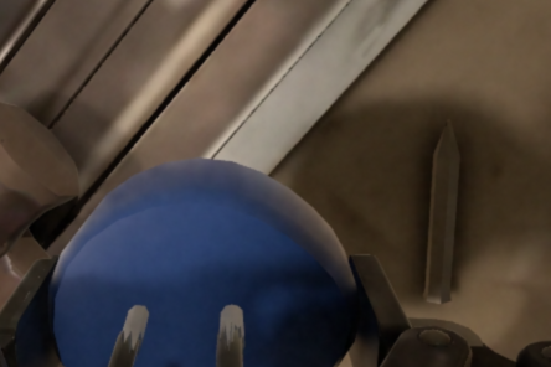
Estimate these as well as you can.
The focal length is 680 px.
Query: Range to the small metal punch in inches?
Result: The small metal punch is at a depth of 9 inches.
